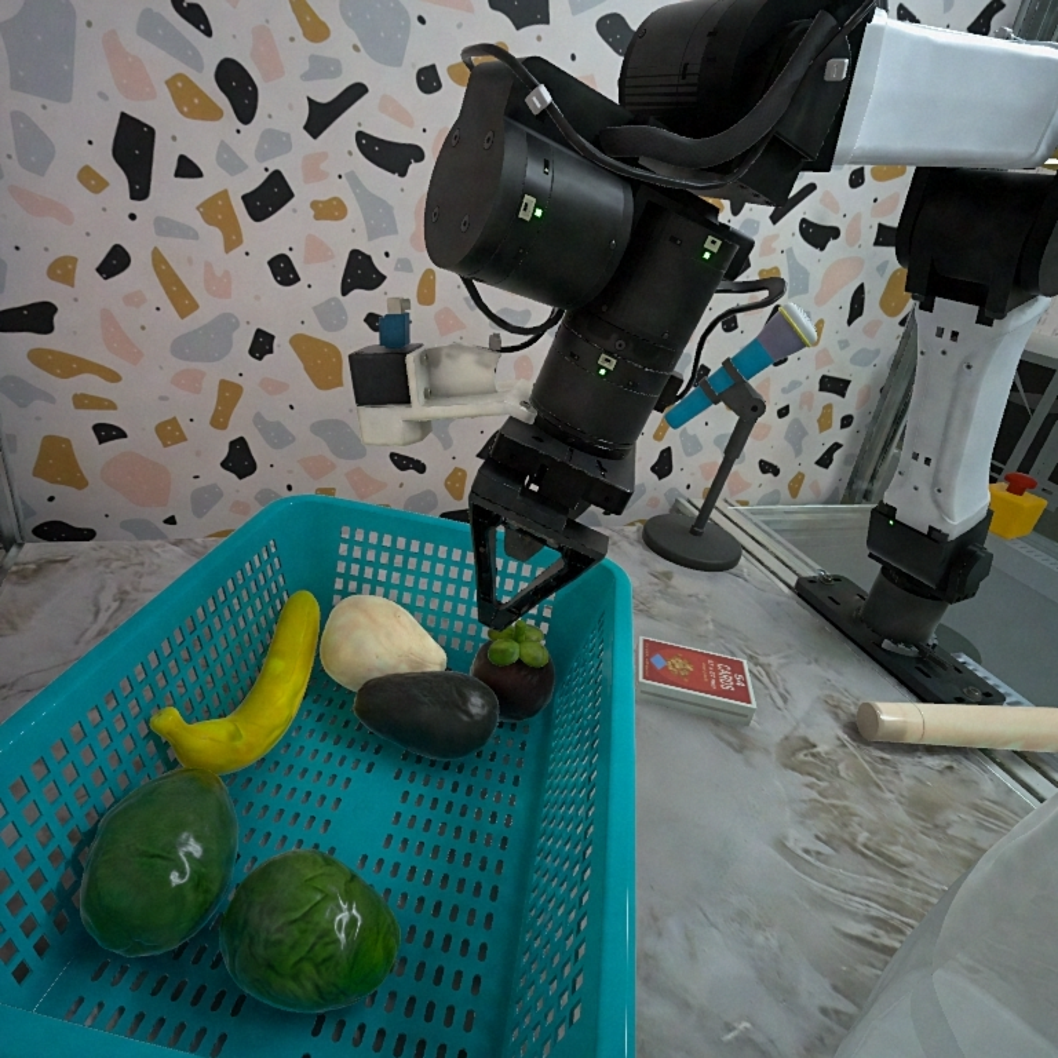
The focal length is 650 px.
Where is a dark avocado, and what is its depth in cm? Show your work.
Position in the image: (458, 712)
Edge pixels: (355, 715), (498, 715)
Apparent size = 498 - 355 = 143 px
Physical size ≈ 9.0 cm
Depth = focal length × physical size / apparent size = 650 × 9.0 / 143 = 40.9 cm
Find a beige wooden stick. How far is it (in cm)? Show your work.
Position in the image: (976, 726)
Edge pixels: (956, 746), (958, 704)
Apparent size = √((958 - 956)² + (746 - 704)²) = 42 px
Physical size ≈ 3.2 cm
Depth = focal length × physical size / apparent size = 650 × 3.2 / 42 = 49.5 cm
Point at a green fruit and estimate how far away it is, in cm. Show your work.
Position in the image: (317, 938)
Edge pixels: (246, 877), (366, 997)
Apparent size = √((366 - 246)² + (997 - 877)²) = 170 px
Physical size ≈ 7.1 cm
Depth = focal length × physical size / apparent size = 650 × 7.1 / 170 = 27.1 cm
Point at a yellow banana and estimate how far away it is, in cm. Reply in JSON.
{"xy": [261, 708], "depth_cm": 38.9}
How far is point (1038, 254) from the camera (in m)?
0.36
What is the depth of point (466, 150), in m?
0.23
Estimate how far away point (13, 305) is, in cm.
53.1
